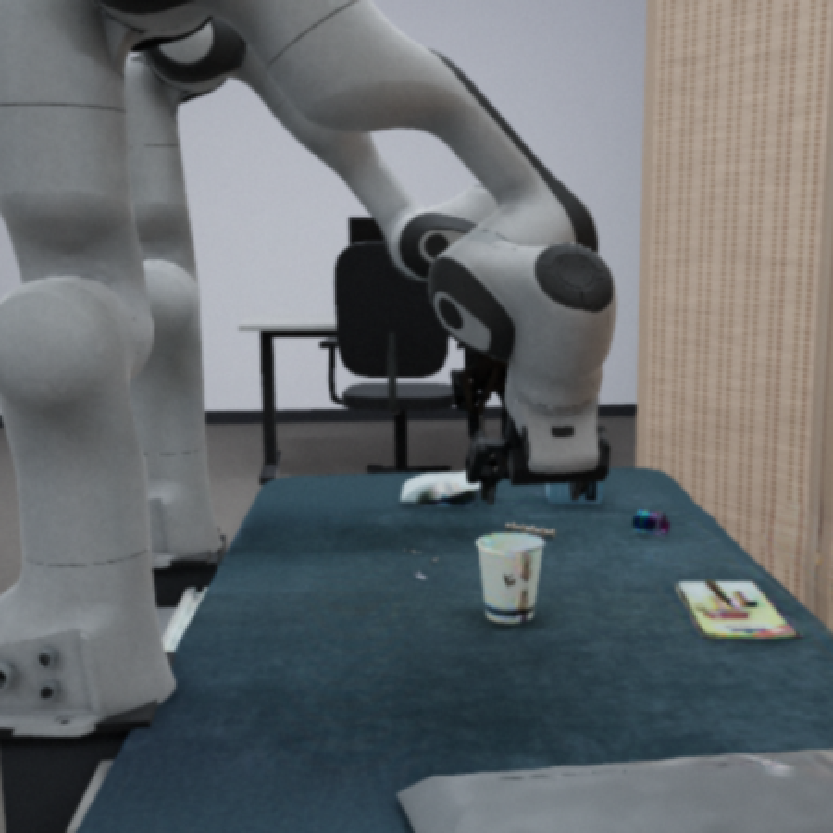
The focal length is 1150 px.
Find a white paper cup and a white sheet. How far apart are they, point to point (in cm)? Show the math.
White paper cup: pixel (511, 552), depth ≈ 125.0 cm
White sheet: pixel (448, 493), depth ≈ 181.1 cm
Gap in the image plane ≈ 11.1 cm
Depth gap = 181.1 - 125.0 = 56.1 cm
Total distance = √(gap in the image plane² + depth gap²) = √(11.1² + 56.1²) = 57.2 cm
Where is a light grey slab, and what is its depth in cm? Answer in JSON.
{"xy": [772, 809], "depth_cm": 82.0}
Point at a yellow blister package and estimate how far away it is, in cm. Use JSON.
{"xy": [709, 608], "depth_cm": 132.0}
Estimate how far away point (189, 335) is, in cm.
144.0
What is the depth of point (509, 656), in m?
1.183
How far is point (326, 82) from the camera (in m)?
0.959
